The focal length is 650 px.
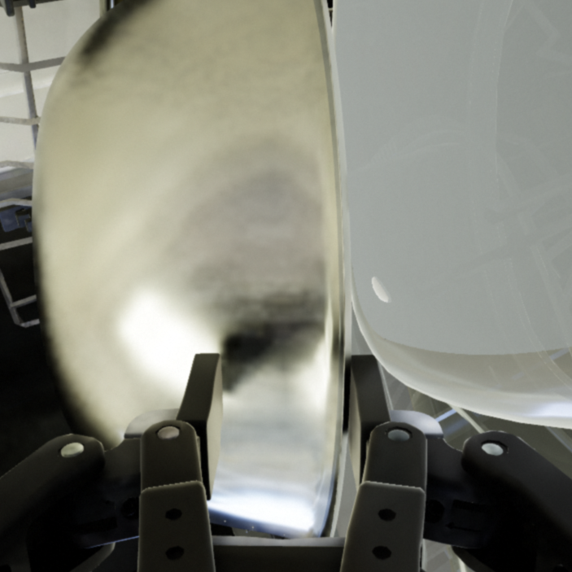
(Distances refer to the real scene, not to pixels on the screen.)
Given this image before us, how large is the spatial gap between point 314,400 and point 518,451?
7.1 centimetres

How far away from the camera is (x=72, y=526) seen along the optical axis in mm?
137

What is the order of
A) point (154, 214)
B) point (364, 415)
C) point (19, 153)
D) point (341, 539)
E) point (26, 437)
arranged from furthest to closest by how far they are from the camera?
1. point (26, 437)
2. point (19, 153)
3. point (154, 214)
4. point (364, 415)
5. point (341, 539)

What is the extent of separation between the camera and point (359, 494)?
0.377ft

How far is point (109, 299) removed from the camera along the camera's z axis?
0.20m

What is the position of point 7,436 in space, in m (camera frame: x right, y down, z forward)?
(-0.401, 0.217, 0.943)

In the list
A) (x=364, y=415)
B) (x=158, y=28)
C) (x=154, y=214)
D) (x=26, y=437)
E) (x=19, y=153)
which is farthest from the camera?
(x=26, y=437)

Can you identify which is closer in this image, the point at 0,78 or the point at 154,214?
the point at 154,214

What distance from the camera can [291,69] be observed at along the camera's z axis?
0.624ft

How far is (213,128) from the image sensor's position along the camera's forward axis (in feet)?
0.62

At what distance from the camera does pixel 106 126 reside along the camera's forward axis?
0.654 feet

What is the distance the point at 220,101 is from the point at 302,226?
0.148ft

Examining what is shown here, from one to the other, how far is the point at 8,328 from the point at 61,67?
1.719ft

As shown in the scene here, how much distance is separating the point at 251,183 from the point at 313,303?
3.8 centimetres

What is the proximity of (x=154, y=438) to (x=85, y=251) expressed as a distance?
8.0cm

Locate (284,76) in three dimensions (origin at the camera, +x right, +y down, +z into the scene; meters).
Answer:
(0.000, -0.061, 0.190)

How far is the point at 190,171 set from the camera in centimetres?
18.7

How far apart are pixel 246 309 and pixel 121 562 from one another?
0.85m

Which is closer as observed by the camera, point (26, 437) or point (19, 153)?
point (19, 153)

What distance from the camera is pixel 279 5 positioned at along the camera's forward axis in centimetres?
20.3

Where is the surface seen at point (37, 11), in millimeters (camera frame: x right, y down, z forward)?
(-176, -195, 465)

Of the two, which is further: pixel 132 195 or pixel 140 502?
pixel 132 195

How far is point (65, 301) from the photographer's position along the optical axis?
8.08 inches
